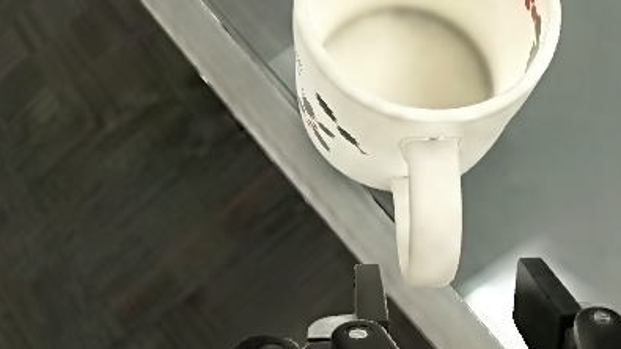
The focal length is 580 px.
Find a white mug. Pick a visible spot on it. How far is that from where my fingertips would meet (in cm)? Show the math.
Where the fingertips would meet: at (446, 287), depth ≈ 17.1 cm
White mug: at (412, 11), depth ≈ 27.8 cm
Ahead = object depth - fingertip depth = 27.8 - 17.1 = 10.7 cm
Right of the fingertips ≈ -0.3 cm
Down from the fingertips ≈ -12.3 cm
Total distance = sqrt(ahead^2 + right^2 + down^2) = sqrt(10.7^2 + (-0.3)^2 + (-12.3)^2) = 16.3 cm
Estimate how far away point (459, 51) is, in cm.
27.8
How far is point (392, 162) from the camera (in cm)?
21.8
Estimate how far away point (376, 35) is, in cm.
27.6
